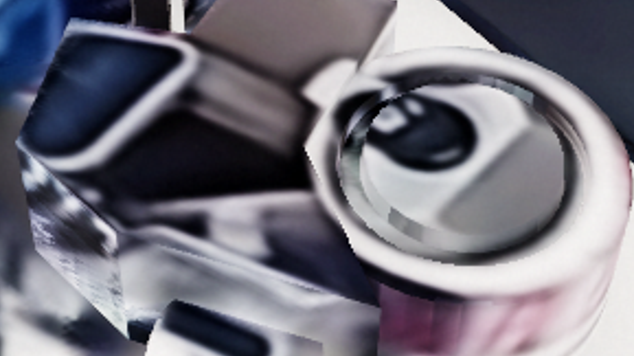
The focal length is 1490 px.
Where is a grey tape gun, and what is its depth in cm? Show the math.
Position in the image: (220, 249)
Opposite edges: (85, 298), (627, 154)
Span in the image = sqrt((627 - 85)^2 + (298 - 154)^2) = 561 px
True span: about 17.3 cm
Distance = focal length * true span / span in the image = 1490 * 17.3 / 561 = 45.9 cm
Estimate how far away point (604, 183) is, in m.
0.446
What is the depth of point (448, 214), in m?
0.434
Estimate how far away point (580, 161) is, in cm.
45.8
